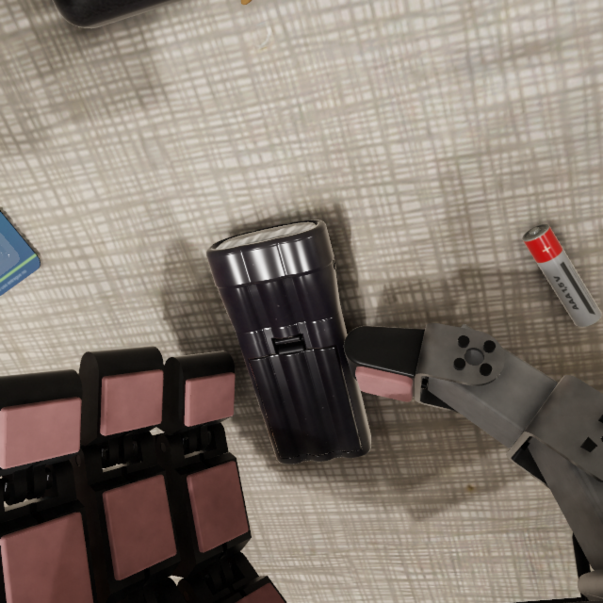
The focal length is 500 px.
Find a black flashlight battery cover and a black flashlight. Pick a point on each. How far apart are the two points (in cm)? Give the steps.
Black flashlight battery cover: at (303, 380), depth ≈ 20.7 cm
Black flashlight: at (261, 282), depth ≈ 19.0 cm
Gap across the image ≈ 4.3 cm
Depth gap = 20.7 − 19.0 = 1.7 cm
Distance = √(gap across the image² + depth gap²) = √(4.3² + 1.7²) = 4.6 cm
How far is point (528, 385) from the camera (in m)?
0.16
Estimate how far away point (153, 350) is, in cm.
19.3
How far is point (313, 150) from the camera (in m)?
0.19
